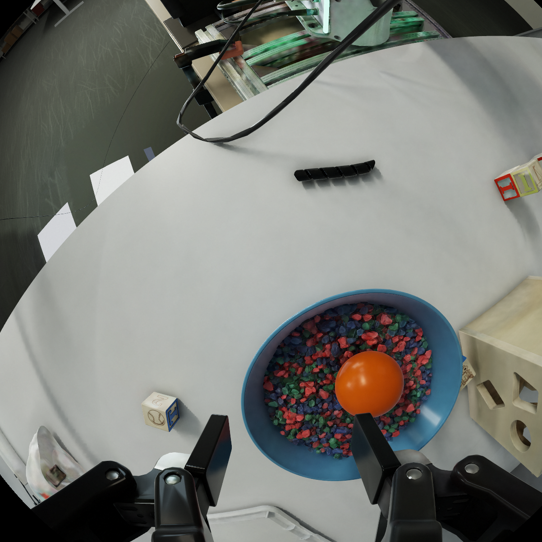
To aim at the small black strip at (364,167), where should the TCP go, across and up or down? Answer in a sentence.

6.9 centimeters right and 16.3 centimeters up should do it.

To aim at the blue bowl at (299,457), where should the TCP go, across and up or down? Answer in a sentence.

1.0 centimeters right and 9.4 centimeters down should do it.

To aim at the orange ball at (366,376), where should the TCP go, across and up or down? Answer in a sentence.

5.0 centimeters right and 0.2 centimeters up should do it.

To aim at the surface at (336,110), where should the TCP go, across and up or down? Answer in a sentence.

5.0 centimeters right and 23.3 centimeters up should do it.

